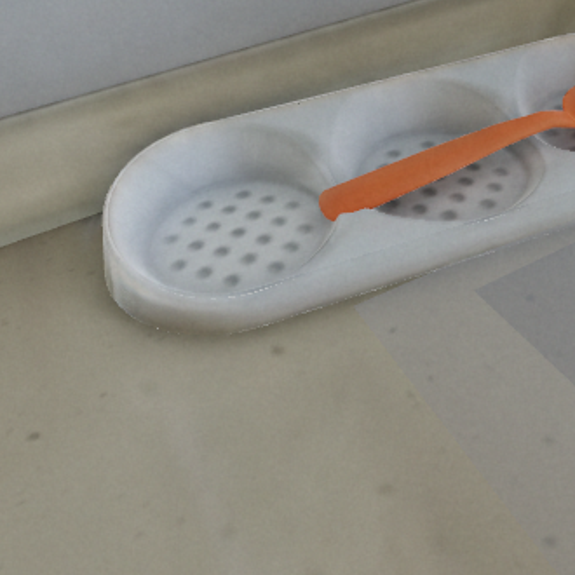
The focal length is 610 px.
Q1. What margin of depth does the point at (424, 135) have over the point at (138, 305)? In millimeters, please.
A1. 64

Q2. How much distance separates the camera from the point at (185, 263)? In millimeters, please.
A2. 240

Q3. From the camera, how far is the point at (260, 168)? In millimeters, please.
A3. 272

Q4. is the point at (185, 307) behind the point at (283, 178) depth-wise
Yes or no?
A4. No

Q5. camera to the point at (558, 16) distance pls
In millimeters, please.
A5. 328

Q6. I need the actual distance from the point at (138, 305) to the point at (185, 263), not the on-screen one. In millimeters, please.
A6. 27

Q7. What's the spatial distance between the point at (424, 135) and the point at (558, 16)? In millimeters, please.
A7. 129

